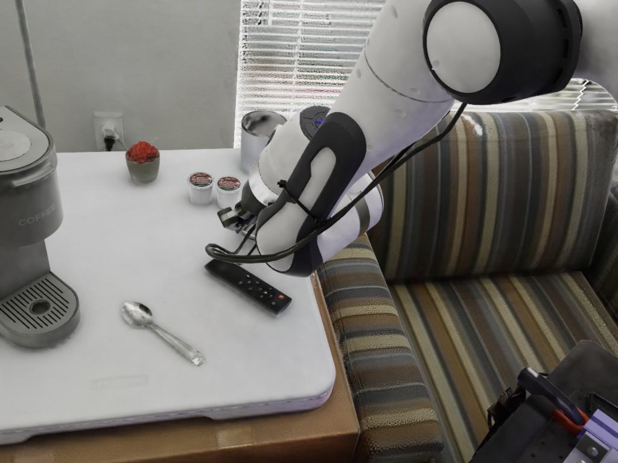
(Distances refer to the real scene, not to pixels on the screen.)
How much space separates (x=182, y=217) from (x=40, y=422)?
0.44 metres

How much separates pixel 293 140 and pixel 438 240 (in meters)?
0.66

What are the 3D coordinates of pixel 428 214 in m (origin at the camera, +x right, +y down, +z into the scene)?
(0.248, -0.036, 1.350)

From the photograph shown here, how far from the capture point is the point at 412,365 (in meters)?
1.03

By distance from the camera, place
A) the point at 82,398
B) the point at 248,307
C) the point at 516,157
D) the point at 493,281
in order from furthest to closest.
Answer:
1. the point at 493,281
2. the point at 516,157
3. the point at 248,307
4. the point at 82,398

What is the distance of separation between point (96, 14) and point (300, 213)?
995 millimetres

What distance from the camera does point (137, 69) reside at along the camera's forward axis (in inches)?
62.34

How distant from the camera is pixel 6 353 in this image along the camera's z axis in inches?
35.20

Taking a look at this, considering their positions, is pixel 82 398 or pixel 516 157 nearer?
pixel 82 398

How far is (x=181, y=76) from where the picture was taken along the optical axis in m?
1.62

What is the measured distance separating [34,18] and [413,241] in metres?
0.98

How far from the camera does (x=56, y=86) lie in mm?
1572

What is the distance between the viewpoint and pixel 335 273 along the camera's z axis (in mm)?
1165

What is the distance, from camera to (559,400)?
830mm

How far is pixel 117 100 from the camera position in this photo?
5.339ft

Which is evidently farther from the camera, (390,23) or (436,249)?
(436,249)

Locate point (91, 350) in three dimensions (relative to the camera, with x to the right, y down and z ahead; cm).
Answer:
(-30.6, 16.8, 91.4)
